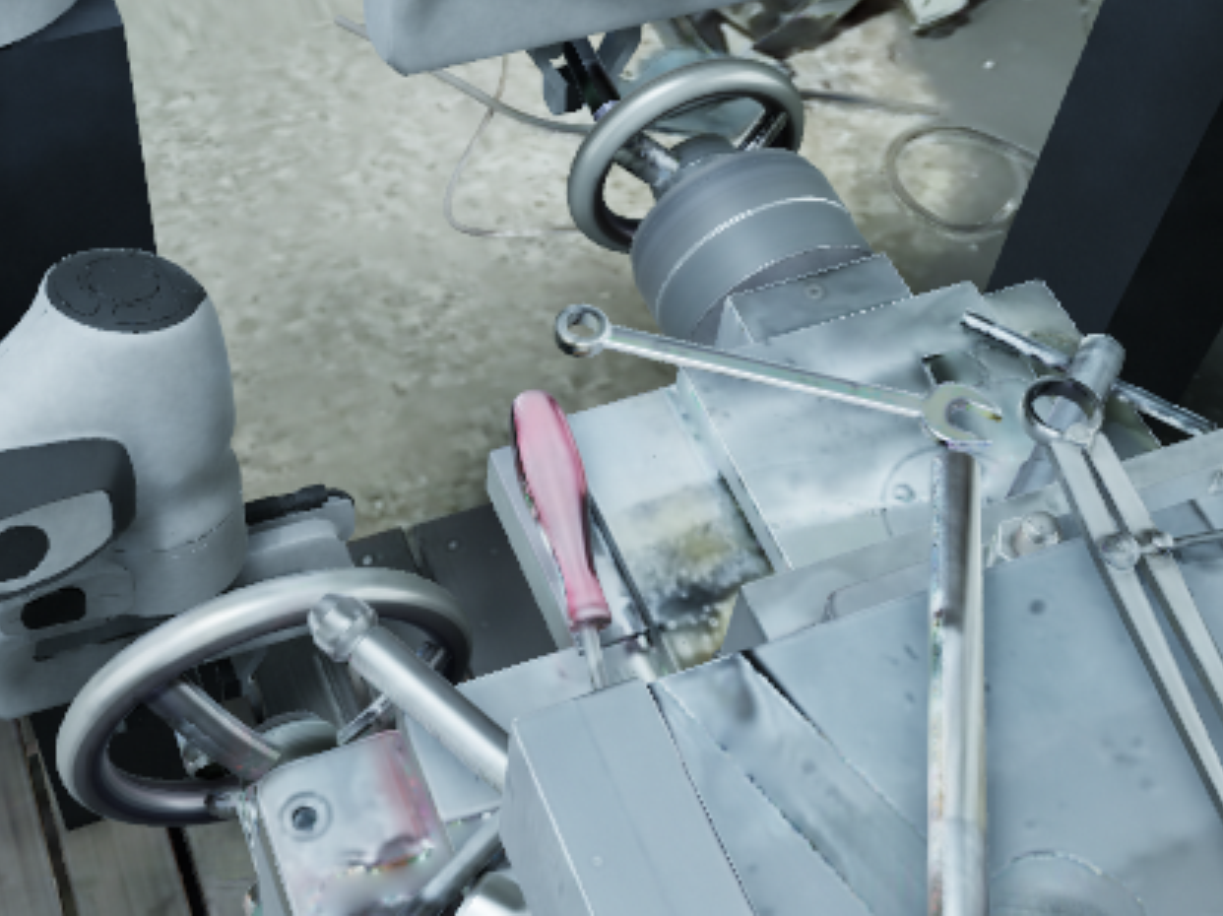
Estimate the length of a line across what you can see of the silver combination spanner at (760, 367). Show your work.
True size: about 16.4 cm
Edges: (556, 317), (950, 415)
Apparent size = sqrt((950 - 556)^2 + (415 - 317)^2) = 406 px
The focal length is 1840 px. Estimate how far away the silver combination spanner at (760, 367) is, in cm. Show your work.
Depth = focal length * true size / apparent size = 1840 * 16.4 / 406 = 74.3 cm
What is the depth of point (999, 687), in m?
0.496
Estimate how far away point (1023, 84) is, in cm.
218.5
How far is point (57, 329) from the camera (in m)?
0.800
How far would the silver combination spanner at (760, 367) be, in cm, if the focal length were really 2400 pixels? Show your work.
Depth = focal length * true size / apparent size = 2400 * 16.4 / 406 = 96.9 cm
